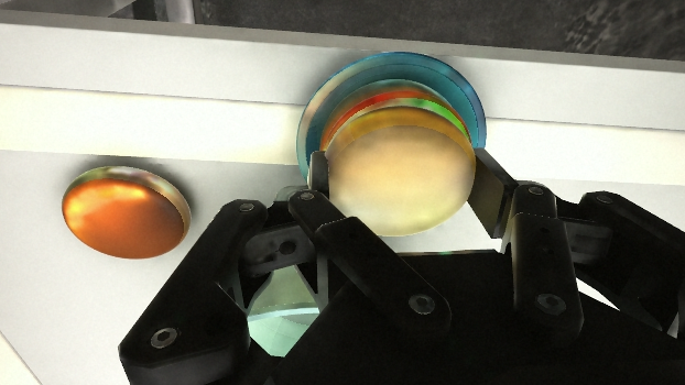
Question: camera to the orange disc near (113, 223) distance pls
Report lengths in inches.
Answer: around 8.6 inches

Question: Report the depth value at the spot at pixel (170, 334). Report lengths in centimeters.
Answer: around 7.4 centimeters

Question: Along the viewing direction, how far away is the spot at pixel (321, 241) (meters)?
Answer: around 0.100 meters

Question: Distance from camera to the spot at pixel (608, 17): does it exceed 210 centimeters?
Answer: no

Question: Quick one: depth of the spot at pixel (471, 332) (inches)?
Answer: around 3.1 inches

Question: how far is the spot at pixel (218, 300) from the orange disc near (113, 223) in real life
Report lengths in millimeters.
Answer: around 171 millimeters

